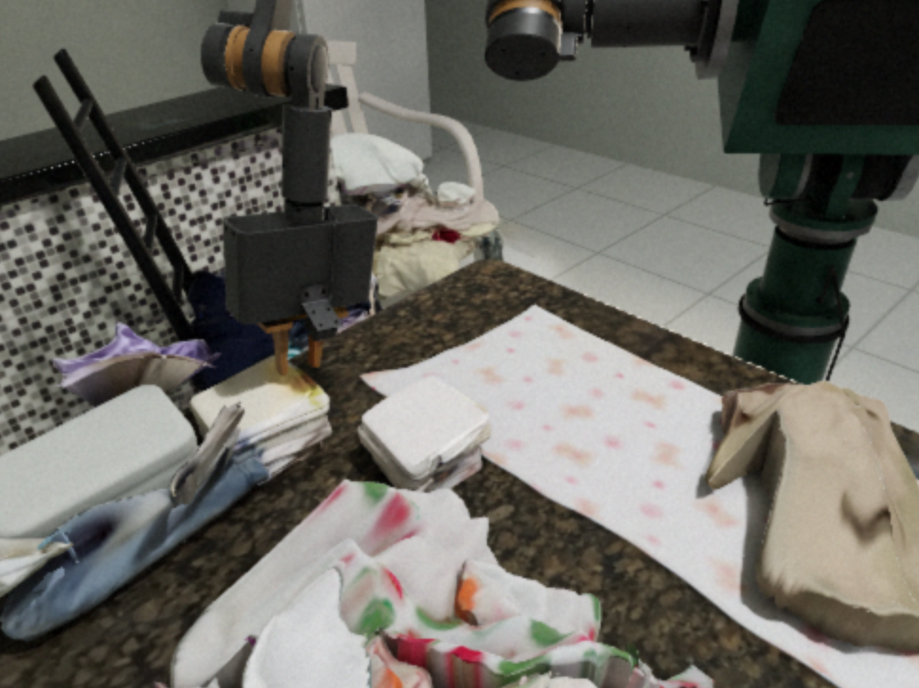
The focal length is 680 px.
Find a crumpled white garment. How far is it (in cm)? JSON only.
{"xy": [302, 677], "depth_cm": 41.2}
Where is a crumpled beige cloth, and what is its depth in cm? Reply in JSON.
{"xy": [859, 567], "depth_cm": 49.8}
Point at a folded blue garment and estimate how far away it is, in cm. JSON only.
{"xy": [95, 558], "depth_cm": 54.4}
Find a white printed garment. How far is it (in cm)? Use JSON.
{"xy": [389, 597], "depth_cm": 44.1}
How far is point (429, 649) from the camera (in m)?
0.400
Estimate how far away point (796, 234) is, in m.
0.919
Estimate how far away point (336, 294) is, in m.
0.651
